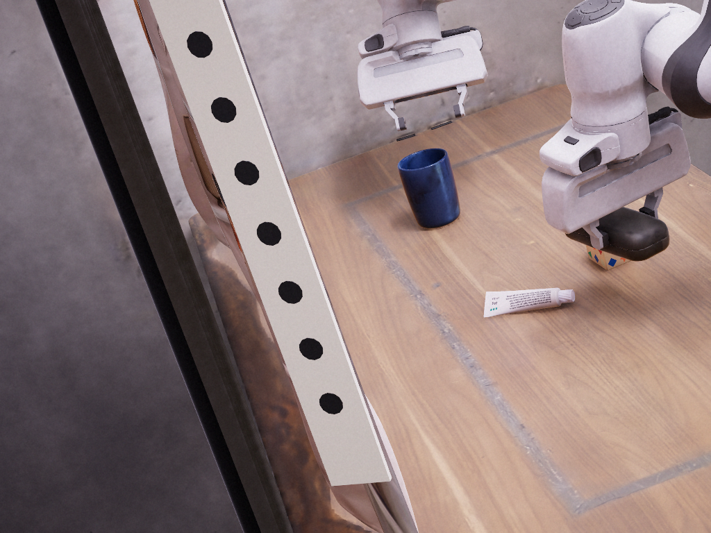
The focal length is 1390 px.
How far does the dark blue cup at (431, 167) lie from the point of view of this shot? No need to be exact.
7 feet

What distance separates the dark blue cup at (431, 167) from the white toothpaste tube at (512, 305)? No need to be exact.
1 foot

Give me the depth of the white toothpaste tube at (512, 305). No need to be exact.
6 feet

